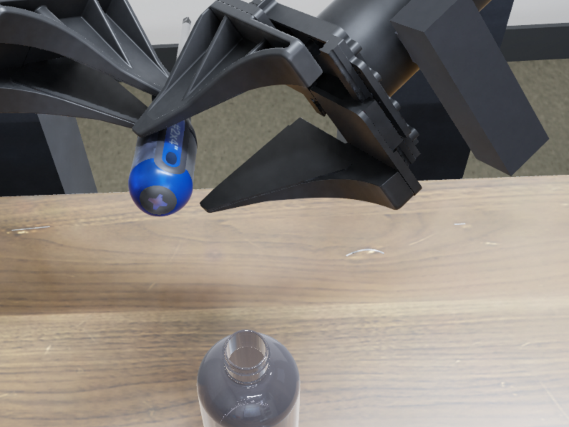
Depth difference? the spot at (285,271) vs. the grey bottle @ (237,407).
A) 17.3 centimetres
B) 2.1 centimetres
C) 4.3 centimetres
D) 8.6 centimetres
A
distance from the grey bottle @ (237,407) to the spot at (11,80)?
A) 12.5 centimetres
B) 22.5 centimetres
C) 6.9 centimetres
B
What depth would a depth sensor at the camera report for the spot at (170,59)?
A) 190.0 centimetres
B) 347.2 centimetres
A
